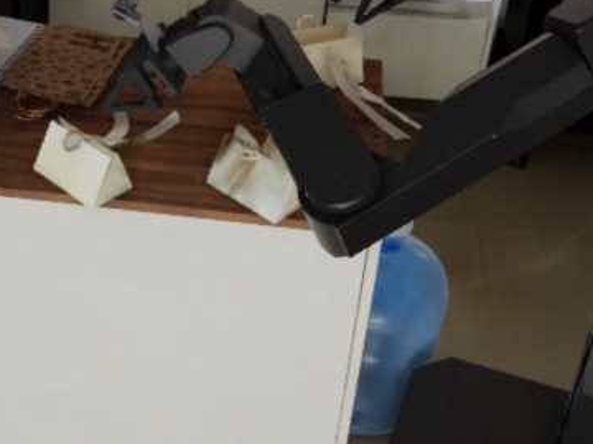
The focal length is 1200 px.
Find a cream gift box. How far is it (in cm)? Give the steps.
Pixel: (65, 161)
Edges: (43, 141), (121, 192)
Span in pixels = sqrt((121 - 43)^2 + (192 - 141)^2) = 93 px
Physical span: about 13.7 cm
Distance from the camera = focal length * physical span / span in pixels = 1200 * 13.7 / 93 = 176.8 cm
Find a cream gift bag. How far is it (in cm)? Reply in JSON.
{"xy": [238, 165], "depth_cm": 166.9}
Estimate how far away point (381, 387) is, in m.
2.380
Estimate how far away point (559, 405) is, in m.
2.221
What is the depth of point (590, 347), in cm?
184.1
